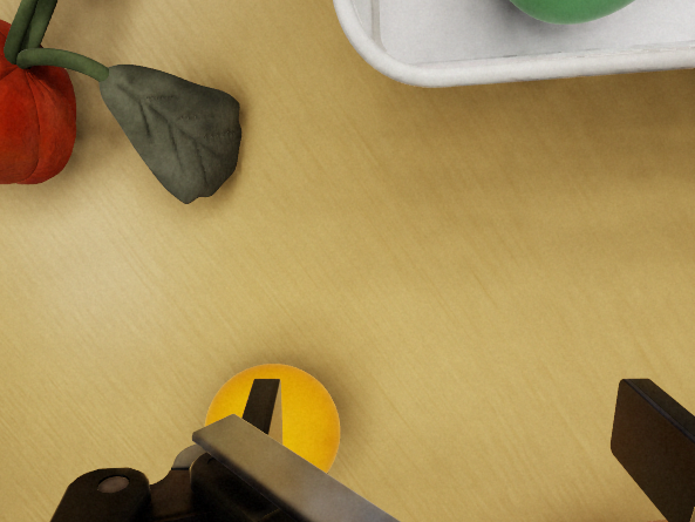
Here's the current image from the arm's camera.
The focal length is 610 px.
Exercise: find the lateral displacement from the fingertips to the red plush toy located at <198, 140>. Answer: 96 mm to the left
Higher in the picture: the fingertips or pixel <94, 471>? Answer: the fingertips
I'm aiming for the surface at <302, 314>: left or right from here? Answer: left
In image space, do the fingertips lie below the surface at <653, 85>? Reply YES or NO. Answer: YES
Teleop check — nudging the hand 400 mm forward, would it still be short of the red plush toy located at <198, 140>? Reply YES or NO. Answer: NO
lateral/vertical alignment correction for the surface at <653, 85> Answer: 132 mm to the right / 87 mm up
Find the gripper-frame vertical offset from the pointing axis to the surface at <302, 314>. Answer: 39 mm down
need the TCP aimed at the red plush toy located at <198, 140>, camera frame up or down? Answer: up
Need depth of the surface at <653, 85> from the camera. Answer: approximately 305 mm
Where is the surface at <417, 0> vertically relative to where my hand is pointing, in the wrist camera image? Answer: 127 mm up
